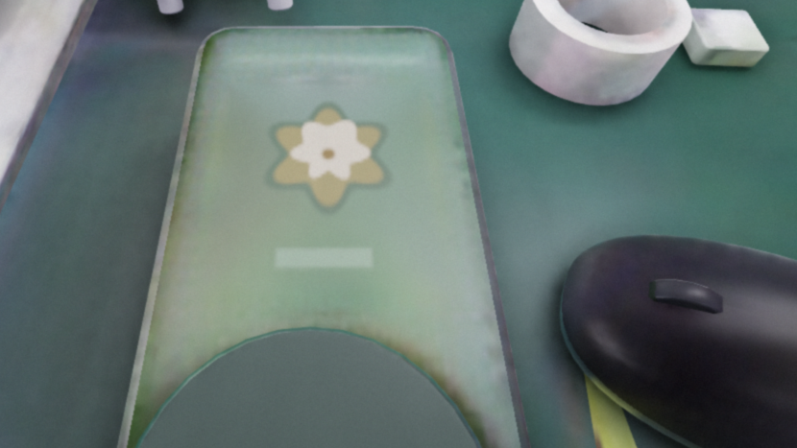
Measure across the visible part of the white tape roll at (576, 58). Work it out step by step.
Physical span ≈ 5.2 cm
Edges: (524, 0), (669, 58)
Span in pixels = √((669 - 524)² + (58 - 0)²) = 156 px
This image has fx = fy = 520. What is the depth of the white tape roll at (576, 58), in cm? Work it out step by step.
Depth = focal length · physical span / span in pixels = 520 · 5.2 / 156 = 17.3 cm
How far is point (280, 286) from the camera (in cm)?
11.0
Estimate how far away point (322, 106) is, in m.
0.138
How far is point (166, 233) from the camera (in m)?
0.117
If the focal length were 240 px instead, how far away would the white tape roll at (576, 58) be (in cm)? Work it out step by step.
Depth = focal length · physical span / span in pixels = 240 · 5.2 / 156 = 8.0 cm
